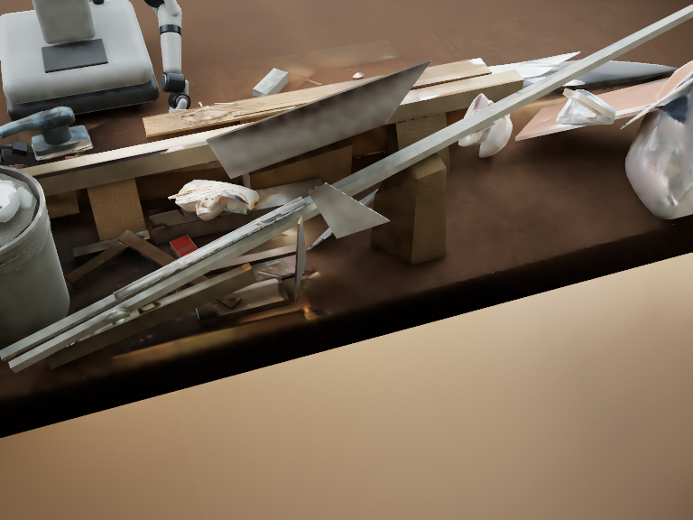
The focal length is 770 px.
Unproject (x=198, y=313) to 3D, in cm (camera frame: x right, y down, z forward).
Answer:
(-39.4, 14.2, 203.5)

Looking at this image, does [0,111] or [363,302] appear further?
[0,111]

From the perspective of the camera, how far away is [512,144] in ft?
8.545

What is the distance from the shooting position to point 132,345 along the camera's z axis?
1.991 meters

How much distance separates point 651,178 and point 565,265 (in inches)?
17.03

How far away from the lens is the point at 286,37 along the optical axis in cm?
300.5

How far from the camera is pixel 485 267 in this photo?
87.38 inches

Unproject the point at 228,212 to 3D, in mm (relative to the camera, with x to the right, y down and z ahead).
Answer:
(-345, -139, 2247)

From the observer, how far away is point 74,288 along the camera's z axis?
2.113 metres

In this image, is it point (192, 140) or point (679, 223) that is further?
point (679, 223)

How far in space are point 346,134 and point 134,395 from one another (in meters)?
0.946

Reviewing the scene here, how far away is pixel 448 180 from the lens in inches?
97.30

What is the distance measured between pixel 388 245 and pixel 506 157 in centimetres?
61.2

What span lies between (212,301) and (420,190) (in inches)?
24.85

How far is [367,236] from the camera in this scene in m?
2.289

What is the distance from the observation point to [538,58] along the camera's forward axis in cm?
296.9

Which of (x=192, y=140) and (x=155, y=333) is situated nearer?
(x=155, y=333)
